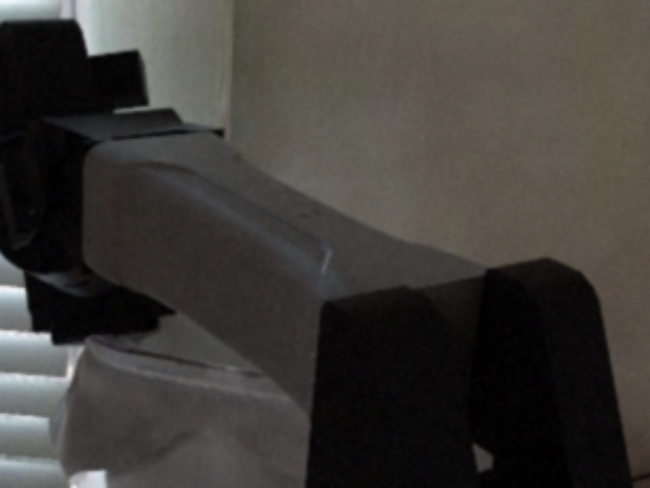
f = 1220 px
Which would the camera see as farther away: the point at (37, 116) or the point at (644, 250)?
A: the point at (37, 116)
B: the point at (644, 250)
B
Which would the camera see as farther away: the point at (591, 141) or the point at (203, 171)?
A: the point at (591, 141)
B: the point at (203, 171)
A
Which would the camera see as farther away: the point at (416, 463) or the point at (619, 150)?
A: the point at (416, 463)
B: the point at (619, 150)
B
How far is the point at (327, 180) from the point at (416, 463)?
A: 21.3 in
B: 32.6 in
B
